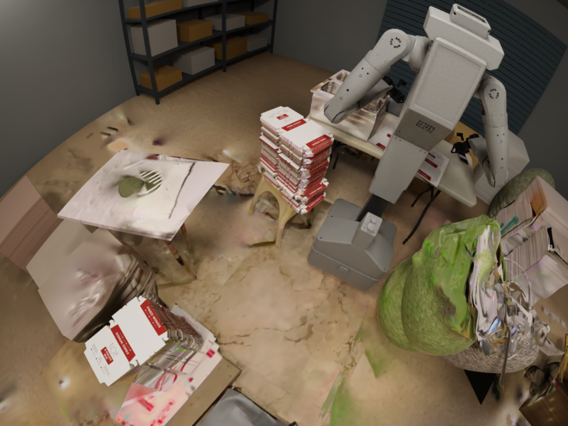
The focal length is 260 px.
Tell me whether the large green bag at (449, 282) is closer to the camera than point (406, 300). yes
Tell me by how much point (263, 118) is farther from the camera than point (181, 182). Measure in m. Digits only. 0.24
What's the z-distance of point (91, 191) from the camera in m? Digits only. 1.00
Is point (463, 240) further away from the camera than point (381, 199)? no
Does the gap between the lens and point (547, 240) exceed 0.8 m? yes
